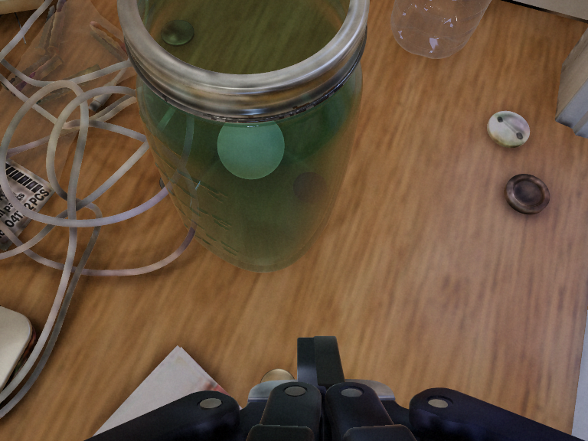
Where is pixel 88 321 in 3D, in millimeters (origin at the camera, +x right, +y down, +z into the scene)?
(-116, 57, 303)

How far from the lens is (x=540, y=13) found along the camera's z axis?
0.41 m

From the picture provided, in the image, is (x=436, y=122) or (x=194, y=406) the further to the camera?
(x=436, y=122)

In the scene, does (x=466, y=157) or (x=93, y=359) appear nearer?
(x=93, y=359)

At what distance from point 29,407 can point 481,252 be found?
26.8cm

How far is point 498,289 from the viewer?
31.8 centimetres

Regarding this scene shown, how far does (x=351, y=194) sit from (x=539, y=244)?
11.9 cm

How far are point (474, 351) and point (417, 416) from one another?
0.21 m

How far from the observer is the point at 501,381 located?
0.30 meters

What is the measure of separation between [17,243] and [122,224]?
5.8 cm

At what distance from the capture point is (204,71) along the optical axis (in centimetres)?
16.9

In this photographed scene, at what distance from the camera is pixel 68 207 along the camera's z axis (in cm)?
25.9

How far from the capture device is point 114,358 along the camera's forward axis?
0.29 metres

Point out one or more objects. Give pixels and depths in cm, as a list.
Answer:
- tangled white cables [29, 102]: 28.2 cm
- dark brown disc [530, 198]: 33.8 cm
- small round disc [513, 135]: 35.7 cm

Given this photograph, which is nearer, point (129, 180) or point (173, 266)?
point (173, 266)

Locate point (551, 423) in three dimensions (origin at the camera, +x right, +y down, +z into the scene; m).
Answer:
(0.137, 0.108, 0.287)

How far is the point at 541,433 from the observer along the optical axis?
0.334 ft

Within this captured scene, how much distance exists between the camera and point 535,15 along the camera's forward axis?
0.41 metres
